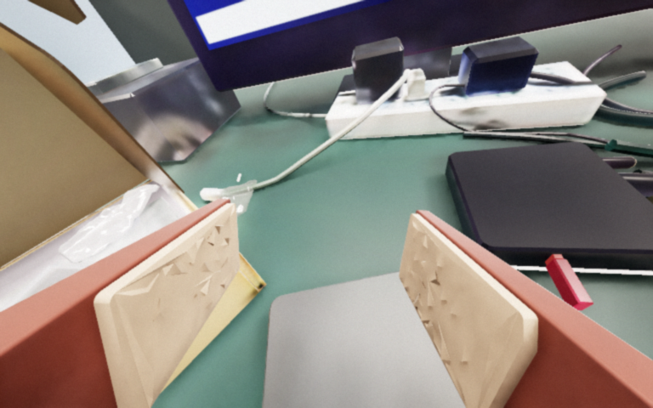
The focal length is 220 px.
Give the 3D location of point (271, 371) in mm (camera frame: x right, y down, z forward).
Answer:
(-30, 92, 119)

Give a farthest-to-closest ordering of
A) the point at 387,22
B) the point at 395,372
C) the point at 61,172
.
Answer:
the point at 387,22 > the point at 61,172 > the point at 395,372

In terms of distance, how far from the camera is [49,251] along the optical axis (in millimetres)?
197

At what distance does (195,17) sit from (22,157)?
299mm

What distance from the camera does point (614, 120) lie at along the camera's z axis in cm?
22.3

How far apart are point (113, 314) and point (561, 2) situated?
429mm

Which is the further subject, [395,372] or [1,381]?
[395,372]

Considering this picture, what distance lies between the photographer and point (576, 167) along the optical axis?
0.541 ft

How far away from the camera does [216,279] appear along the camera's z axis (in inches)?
2.09

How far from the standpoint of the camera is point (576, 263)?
0.439ft

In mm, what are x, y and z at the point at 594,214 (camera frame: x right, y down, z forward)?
(170, 7, 138)

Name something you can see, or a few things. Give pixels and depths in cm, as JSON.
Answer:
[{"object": "white power cable", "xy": [321, 148], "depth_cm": 27.1}, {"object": "small red stick", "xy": [563, 268], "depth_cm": 12.5}]

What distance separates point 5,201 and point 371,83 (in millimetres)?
347

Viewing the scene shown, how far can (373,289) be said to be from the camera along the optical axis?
137 millimetres

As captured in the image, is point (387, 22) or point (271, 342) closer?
point (271, 342)

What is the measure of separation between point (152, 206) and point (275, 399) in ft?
0.74

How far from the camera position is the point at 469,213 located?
0.16 m

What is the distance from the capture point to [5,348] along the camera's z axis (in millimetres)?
19
